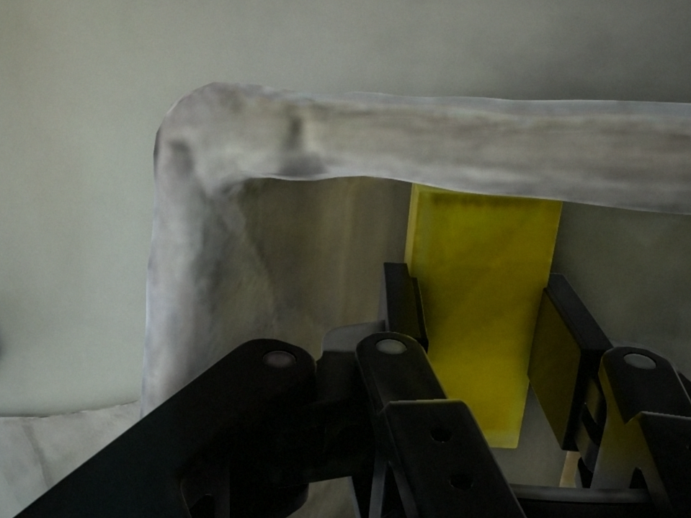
Prompt: What's the depth of pixel column 424, row 303 in this frame, in centimeters? Just the number.
Response: 15.5

Prompt: Can you tell how far pixel column 255, row 404 is from the camera, in centimeters? Just the number.
Response: 10.4

Prompt: How far apart are pixel column 255, row 404 and pixel column 412, row 93 in real space, point to point, in centimeters? Just the number.
Response: 11.1

Prompt: How far away does pixel column 426, row 472 sit from the point where this was shot, in centimeters? Just the number.
Response: 8.4

Prompt: What's the length of the vector from pixel column 106, row 395 to pixel column 424, row 303, in centimeters? Just the number.
Response: 15.8

Prompt: Answer this for the image: pixel column 412, row 93 closer to the camera than pixel column 106, row 395?
Response: Yes.

